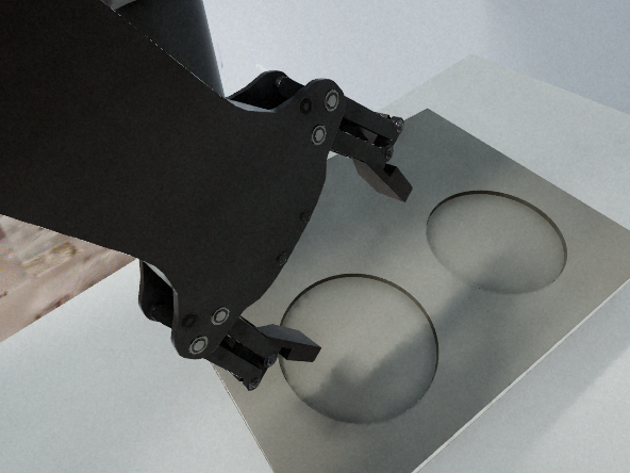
Camera-to-pixel <590, 305> range in inches? Number only.
8.5
Pixel <20, 26> is how far from the camera in inches? Number only.
2.6
Judging by depth only, is pixel <172, 169> nearer to the viewer than pixel <428, 172>? Reply YES or NO.
YES.
Give me the direct distance from pixel <556, 245> to pixel <70, 34>. In inches, please. Number only.
10.1
What's the distance from my viewpoint to pixel <556, 245> in inches? Number only.
9.6
how far away is pixel <70, 34> from the camera in this shot
In inches, please. Number only.
2.8
Please give distance of pixel <428, 172> from pixel <590, 305>. In inches, please. Number only.
4.9
